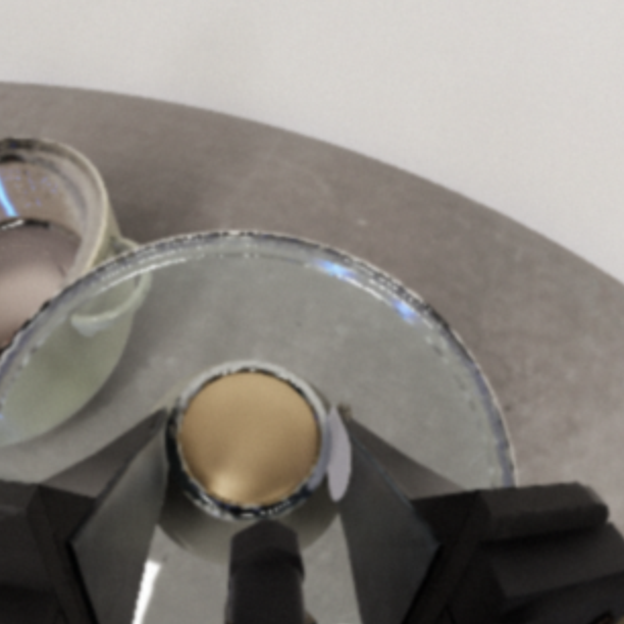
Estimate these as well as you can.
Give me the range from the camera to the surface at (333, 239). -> ~47.9 cm.
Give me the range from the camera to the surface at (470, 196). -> ~57.7 cm.
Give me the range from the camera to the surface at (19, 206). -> ~35.1 cm.
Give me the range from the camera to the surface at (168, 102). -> ~57.3 cm.
